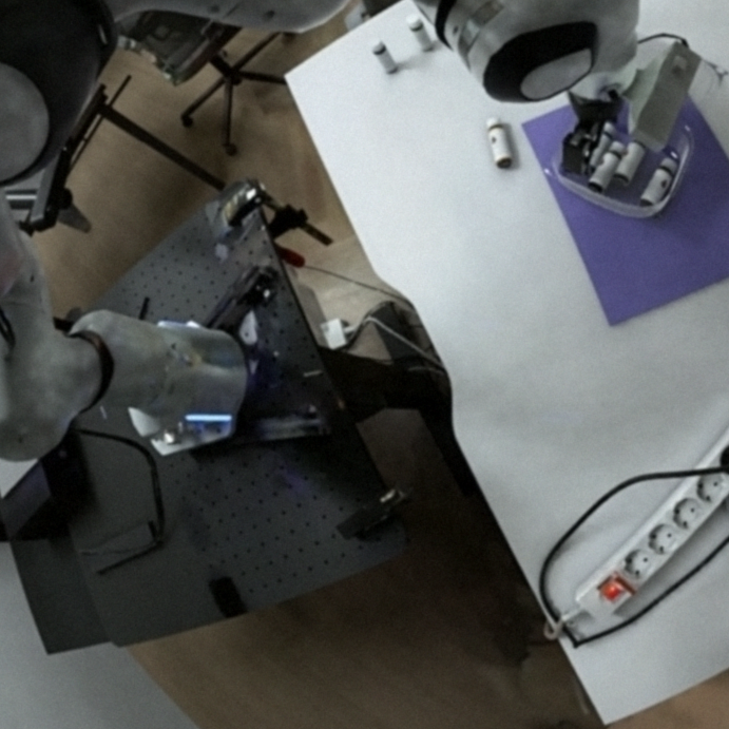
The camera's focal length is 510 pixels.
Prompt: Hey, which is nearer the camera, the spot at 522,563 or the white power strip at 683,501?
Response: the white power strip at 683,501

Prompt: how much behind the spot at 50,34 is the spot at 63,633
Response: approx. 79.6 centimeters

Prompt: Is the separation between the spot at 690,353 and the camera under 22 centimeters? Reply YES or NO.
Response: NO

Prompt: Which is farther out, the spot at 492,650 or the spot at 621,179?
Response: the spot at 492,650

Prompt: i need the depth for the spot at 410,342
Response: approx. 138.4 centimeters

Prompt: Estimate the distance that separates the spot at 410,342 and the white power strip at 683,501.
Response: approx. 93.8 centimeters

